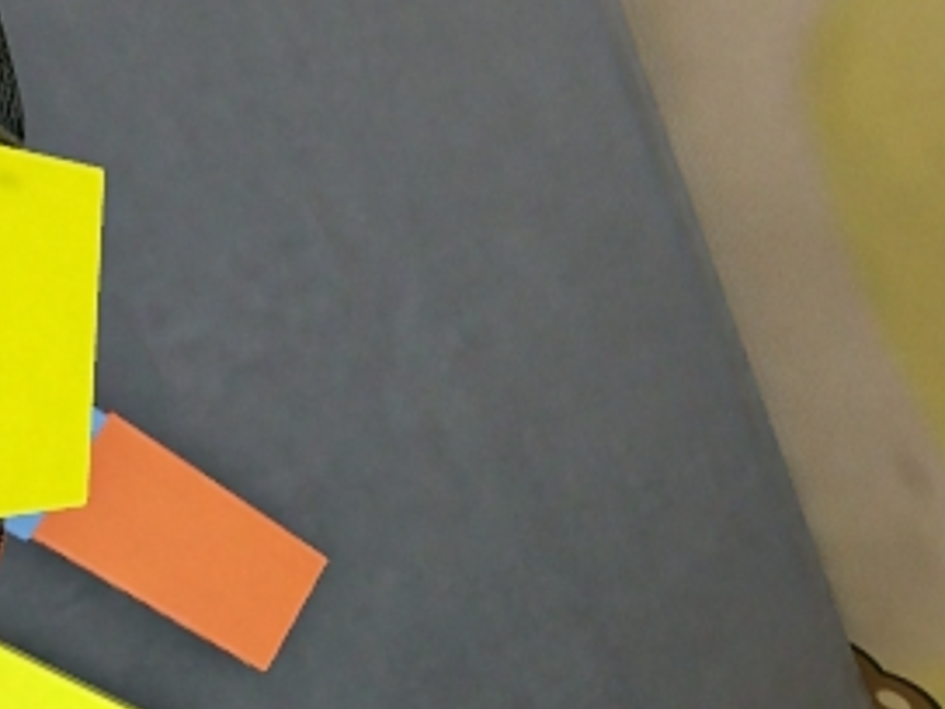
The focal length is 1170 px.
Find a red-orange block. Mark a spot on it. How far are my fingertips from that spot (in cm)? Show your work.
Where the fingertips would meet: pixel (1, 332), depth: about 19.7 cm
Red-orange block: pixel (196, 523), depth: about 24.4 cm
Forward = object depth - fingertip depth = 24.4 - 19.7 = 4.7 cm
Right of the fingertips: about 2.4 cm
Down from the fingertips: about 3.9 cm
Total distance = sqrt(forward^2 + right^2 + down^2) = sqrt(4.7^2 + 2.4^2 + 3.9^2) = 6.6 cm
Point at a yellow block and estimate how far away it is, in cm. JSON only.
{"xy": [8, 304], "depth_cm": 18.0}
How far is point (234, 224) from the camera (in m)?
0.26
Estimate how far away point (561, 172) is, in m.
0.32
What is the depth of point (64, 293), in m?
0.19
